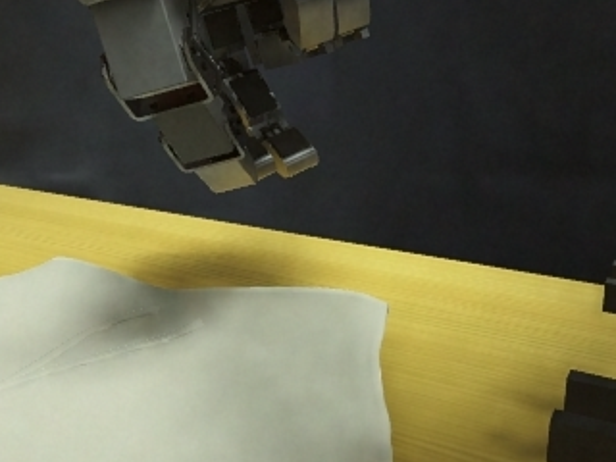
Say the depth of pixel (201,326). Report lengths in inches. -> 15.9 in
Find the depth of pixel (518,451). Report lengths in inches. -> 11.7 in
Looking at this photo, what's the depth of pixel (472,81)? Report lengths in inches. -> 38.7 in
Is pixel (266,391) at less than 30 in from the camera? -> Yes
